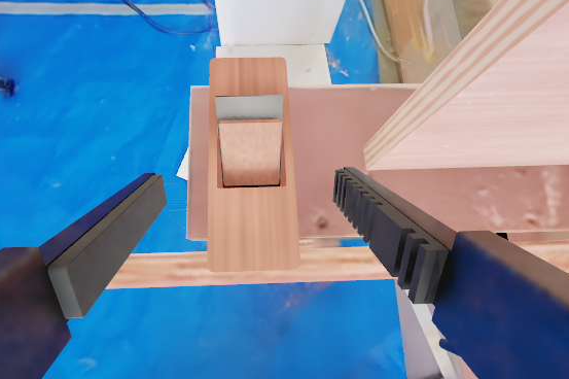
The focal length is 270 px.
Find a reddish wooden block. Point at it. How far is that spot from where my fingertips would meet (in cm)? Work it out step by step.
Where the fingertips would meet: pixel (250, 186), depth ≈ 9.8 cm
Reddish wooden block: pixel (249, 144), depth ≈ 12.3 cm
Ahead = object depth − fingertip depth = 12.3 − 9.8 = 2.5 cm
Right of the fingertips ≈ -0.1 cm
Down from the fingertips ≈ -2.1 cm
Distance = √(ahead² + right² + down²) = √(2.5² + (-0.1)² + (-2.1)²) = 3.3 cm
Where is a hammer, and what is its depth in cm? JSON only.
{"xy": [7, 95], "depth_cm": 80.4}
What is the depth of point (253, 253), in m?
0.115
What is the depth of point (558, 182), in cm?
15.7
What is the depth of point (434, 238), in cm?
5.0
